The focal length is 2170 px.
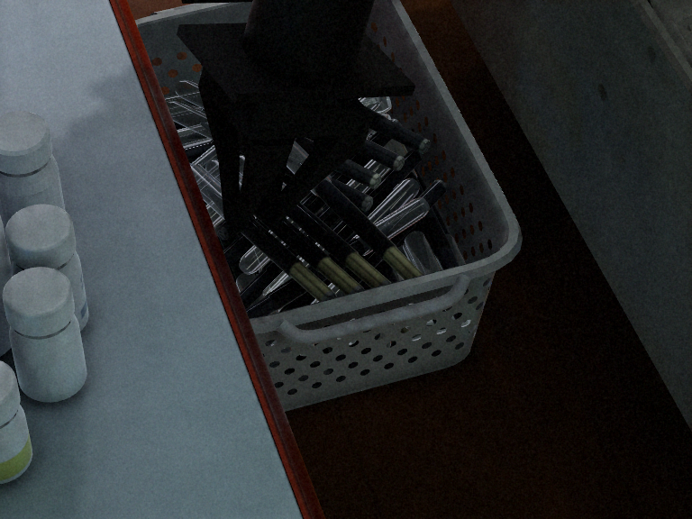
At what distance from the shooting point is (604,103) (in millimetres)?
1059

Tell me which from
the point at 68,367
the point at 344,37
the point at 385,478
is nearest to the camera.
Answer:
the point at 68,367

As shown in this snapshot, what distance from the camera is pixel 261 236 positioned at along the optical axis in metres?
1.130

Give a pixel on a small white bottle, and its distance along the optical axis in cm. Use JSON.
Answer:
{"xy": [39, 366], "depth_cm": 92.0}

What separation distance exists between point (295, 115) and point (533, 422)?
221 mm

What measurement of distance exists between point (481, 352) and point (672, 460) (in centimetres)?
12.2

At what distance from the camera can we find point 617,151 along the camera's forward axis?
105.7 centimetres

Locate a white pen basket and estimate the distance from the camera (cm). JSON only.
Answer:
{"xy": [363, 368], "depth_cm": 114.6}

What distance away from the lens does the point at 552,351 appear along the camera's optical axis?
118.1 cm

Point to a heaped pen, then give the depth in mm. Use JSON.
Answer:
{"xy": [405, 219], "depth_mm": 1147}

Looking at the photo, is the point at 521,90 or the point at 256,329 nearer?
the point at 256,329

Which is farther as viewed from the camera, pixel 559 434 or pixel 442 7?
pixel 442 7

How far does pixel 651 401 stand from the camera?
115.6 cm

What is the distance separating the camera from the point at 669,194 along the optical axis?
3.288ft

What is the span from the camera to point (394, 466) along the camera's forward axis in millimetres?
1130

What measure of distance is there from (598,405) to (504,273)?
0.107 metres

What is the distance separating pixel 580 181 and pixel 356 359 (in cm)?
14.9

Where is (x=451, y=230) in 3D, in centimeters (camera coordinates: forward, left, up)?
(119.2, -5.8, 1.6)

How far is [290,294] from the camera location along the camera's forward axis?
1.115 m

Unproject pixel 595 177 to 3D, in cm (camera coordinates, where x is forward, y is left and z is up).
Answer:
(110.0, -12.6, 4.1)
